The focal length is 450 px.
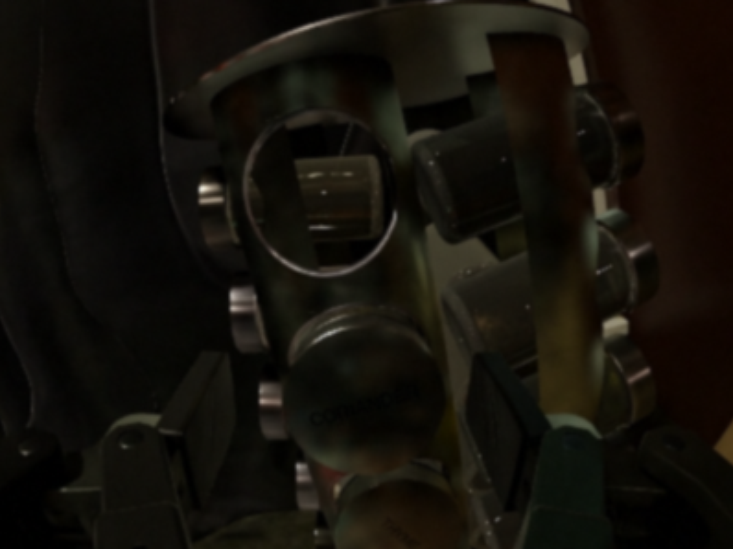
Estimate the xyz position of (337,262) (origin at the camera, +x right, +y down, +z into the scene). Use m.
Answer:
(-0.017, -0.007, 0.263)

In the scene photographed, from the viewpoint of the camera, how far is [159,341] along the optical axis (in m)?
0.428

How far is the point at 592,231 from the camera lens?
14.9cm

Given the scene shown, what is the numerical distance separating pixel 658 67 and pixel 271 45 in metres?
0.357

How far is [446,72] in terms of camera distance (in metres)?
0.174

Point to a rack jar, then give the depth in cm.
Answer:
(630, 369), 17.0 cm

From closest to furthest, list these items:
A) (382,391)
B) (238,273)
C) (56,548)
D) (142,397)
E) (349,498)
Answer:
(56,548) < (382,391) < (349,498) < (238,273) < (142,397)

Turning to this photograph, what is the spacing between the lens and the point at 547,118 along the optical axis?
0.432 ft

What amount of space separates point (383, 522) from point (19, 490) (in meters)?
0.112

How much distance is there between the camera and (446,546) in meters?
0.134

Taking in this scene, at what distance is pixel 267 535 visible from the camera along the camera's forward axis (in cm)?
36.5

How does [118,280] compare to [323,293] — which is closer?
[323,293]

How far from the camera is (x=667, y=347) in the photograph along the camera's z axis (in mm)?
381

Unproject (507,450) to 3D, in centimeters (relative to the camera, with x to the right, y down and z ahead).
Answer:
(2.9, 3.5, 8.4)

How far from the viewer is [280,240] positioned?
7.87 inches

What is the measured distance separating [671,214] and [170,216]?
1.634 feet

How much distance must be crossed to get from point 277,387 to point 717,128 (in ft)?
1.138

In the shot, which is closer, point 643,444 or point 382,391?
point 643,444
